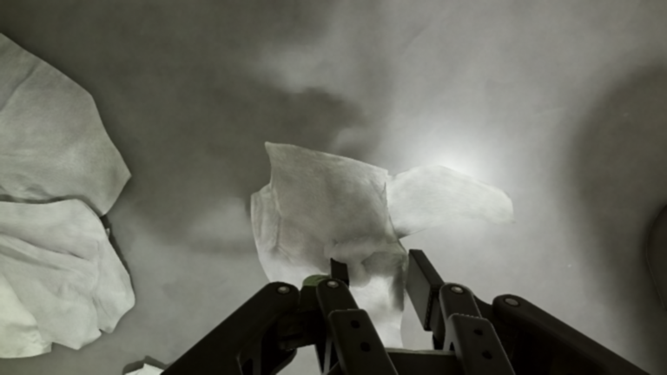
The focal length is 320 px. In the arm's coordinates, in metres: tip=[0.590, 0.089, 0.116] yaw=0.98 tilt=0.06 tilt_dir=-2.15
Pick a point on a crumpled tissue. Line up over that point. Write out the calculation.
Crumpled tissue: pixel (49, 266)
Where the gripper would land: (365, 206)
Offset right in the image ≈ -0.266 m
Offset up in the image ≈ -0.071 m
Image right, in the arm's axes = (cos(yaw), sin(yaw)) = (cos(0.98), sin(0.98)) = (0.557, 0.830)
Image up, in the arm's axes = (-sin(yaw), cos(yaw)) = (-0.830, 0.557)
Move = offset right × image right + offset up × image up = -0.266 × (0.557, 0.830) + (-0.071) × (-0.830, 0.557) = (-0.089, -0.260) m
Goal = tip + move = (0.590, 0.089) + (-0.089, -0.260) = (0.501, -0.171) m
Length of the move = √((-0.089)² + (-0.260)²) = 0.275 m
Lined up before the move (within 0.02 m)? 0.275 ≥ 0.02, so no
